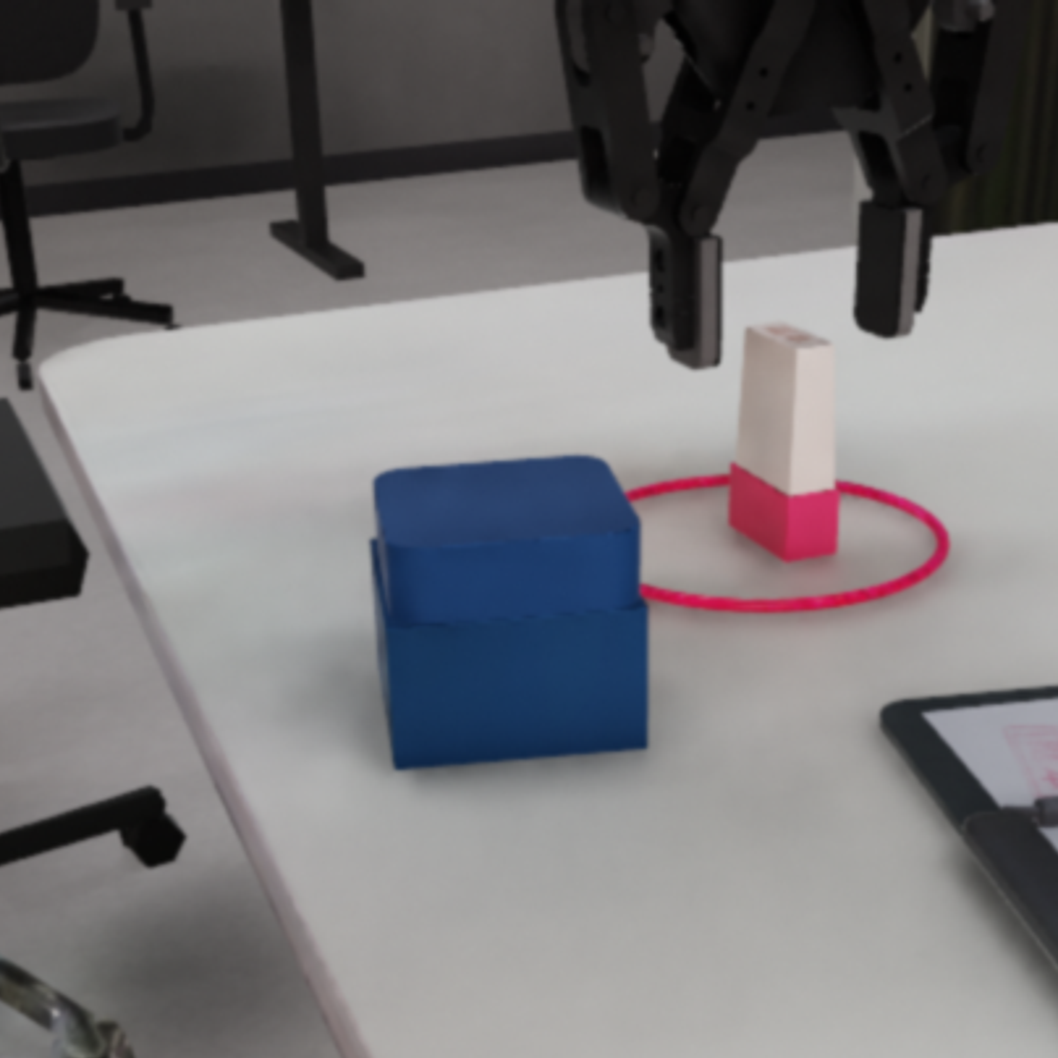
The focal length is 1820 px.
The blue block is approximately 6.3 cm in width.
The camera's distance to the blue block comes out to 41.9 cm.
